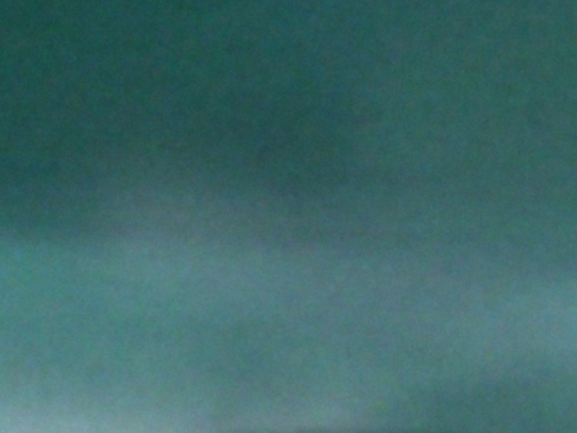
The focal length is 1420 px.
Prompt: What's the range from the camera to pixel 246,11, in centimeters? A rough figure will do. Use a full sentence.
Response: Along the camera's viewing axis, pixel 246,11 is 22 centimeters out.

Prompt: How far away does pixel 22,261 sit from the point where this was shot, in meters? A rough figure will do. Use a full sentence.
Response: The camera is separated from pixel 22,261 by 0.22 meters.

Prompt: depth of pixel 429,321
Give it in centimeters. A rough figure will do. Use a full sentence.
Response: Measured from the camera, pixel 429,321 is 21 centimeters away.

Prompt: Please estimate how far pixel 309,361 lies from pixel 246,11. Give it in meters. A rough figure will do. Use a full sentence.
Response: The vector from pixel 309,361 to pixel 246,11 has a length of 0.05 meters.

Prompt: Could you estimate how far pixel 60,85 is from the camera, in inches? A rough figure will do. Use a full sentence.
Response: The distance from the camera to pixel 60,85 is 9 inches.

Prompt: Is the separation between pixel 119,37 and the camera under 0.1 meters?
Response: no

